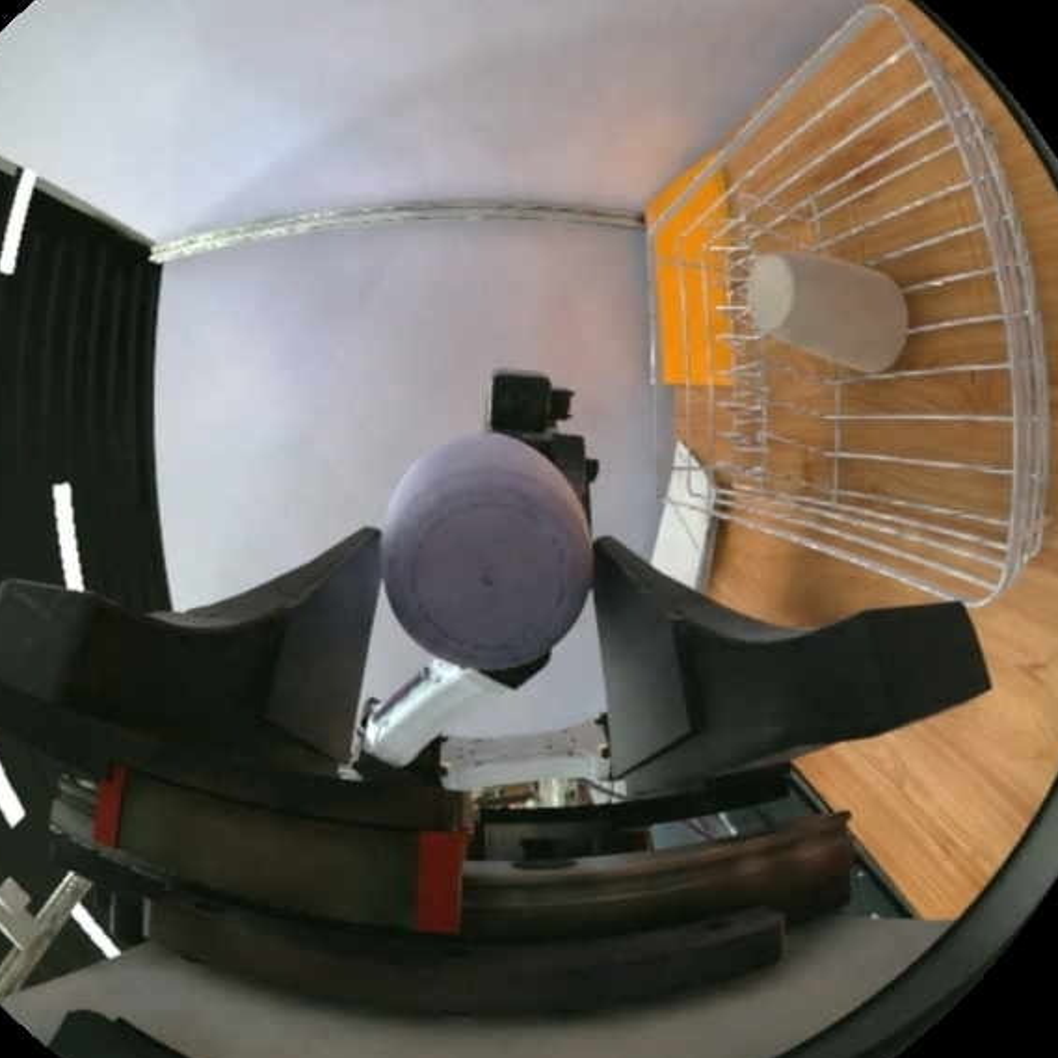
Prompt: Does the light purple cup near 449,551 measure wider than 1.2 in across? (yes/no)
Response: Yes

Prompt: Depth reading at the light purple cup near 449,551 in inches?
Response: That's 4.5 in.

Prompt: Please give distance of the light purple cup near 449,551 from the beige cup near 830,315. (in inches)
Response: Around 10.8 in, point to point.

